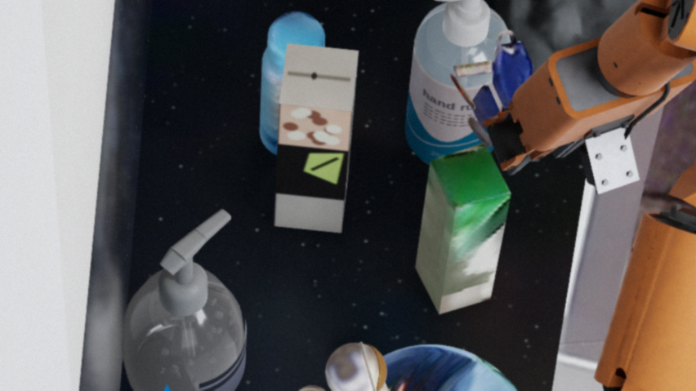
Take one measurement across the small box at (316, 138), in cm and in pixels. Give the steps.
Actual size ≈ 4.8 cm
Opposite edges: (277, 135), (351, 141)
Apparent size = √((351 - 277)² + (141 - 135)²) = 74 px
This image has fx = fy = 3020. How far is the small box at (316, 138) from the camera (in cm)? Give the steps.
Depth = focal length × actual size / apparent size = 3020 × 4.8 / 74 = 195.9 cm
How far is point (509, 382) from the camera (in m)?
1.92
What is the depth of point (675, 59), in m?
1.58
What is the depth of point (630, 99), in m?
1.67
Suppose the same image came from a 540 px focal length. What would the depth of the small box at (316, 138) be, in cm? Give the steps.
Depth = focal length × actual size / apparent size = 540 × 4.8 / 74 = 35.0 cm
